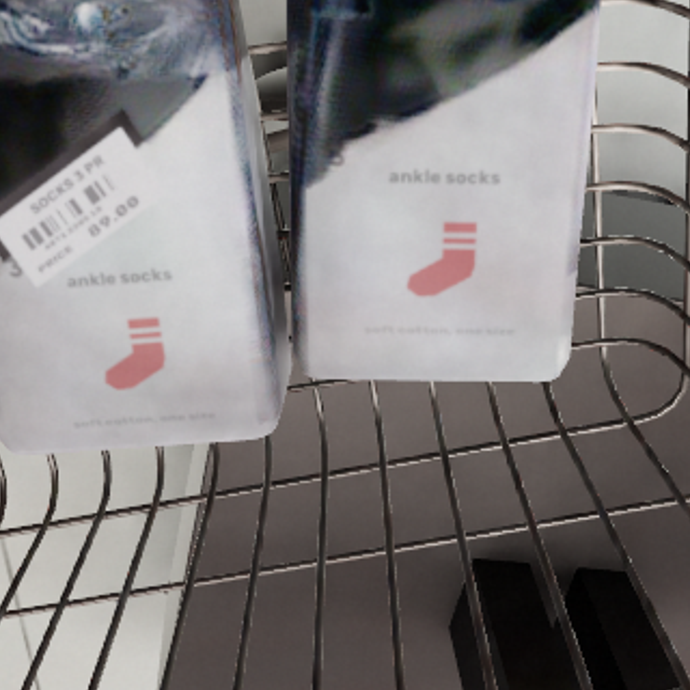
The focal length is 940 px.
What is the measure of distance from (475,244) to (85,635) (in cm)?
98.2

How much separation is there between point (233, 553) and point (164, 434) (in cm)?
46.9

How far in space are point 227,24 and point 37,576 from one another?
36.74 inches

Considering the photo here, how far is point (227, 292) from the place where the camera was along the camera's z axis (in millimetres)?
307

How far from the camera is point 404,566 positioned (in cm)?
80.3

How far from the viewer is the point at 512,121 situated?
0.277 metres

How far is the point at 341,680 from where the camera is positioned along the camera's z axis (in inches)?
34.20

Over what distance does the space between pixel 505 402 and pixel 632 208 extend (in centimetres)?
25.2

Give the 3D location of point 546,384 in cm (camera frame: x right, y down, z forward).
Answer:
(8.2, 1.5, 38.2)

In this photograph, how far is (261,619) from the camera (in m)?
0.821

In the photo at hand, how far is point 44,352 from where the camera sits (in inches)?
12.59

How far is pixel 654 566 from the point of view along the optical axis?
830 mm

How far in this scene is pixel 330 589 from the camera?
0.810m

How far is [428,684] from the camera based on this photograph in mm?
882

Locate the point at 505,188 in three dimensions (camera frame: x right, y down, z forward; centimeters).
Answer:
(5.0, -4.9, 28.6)

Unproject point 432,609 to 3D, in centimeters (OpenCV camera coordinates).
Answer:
(7.7, 22.1, 83.3)
